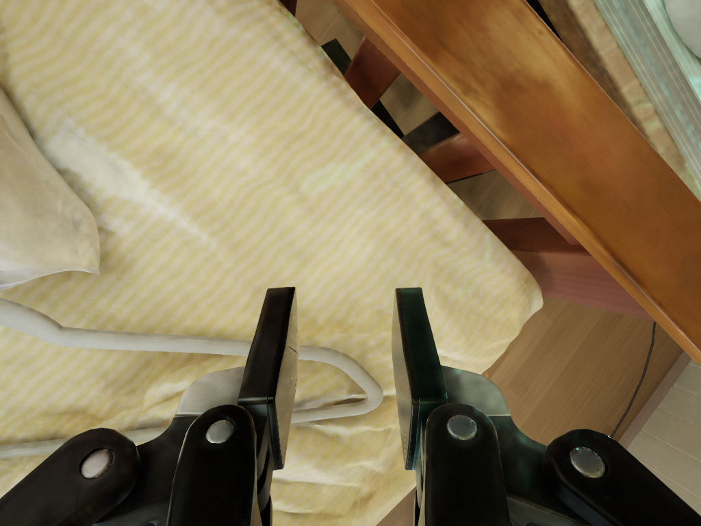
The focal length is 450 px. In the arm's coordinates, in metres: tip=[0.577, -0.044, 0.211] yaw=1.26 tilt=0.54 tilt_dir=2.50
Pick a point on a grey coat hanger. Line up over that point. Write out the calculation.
Grey coat hanger: at (89, 340)
Going straight down, the gripper lands at: (293, 263)
Offset right in the picture ~ -0.109 m
Offset up in the picture ~ -0.033 m
Picture right, in the arm's axes = (cos(yaw), sin(yaw)) = (cos(1.26), sin(1.26)) = (0.306, 0.952)
Picture up, in the arm's axes = (-sin(yaw), cos(yaw)) = (-0.952, 0.306)
Move = offset right * picture right + offset up * picture up = -0.109 * (0.306, 0.952) + (-0.033) * (-0.952, 0.306) = (-0.002, -0.114) m
Target = tip + move = (0.577, -0.044) + (-0.002, -0.114) = (0.575, -0.158) m
Distance to move = sqrt((-0.002)**2 + (-0.114)**2) = 0.114 m
Lined up before the move (within 0.02 m)? 0.114 >= 0.02, so no
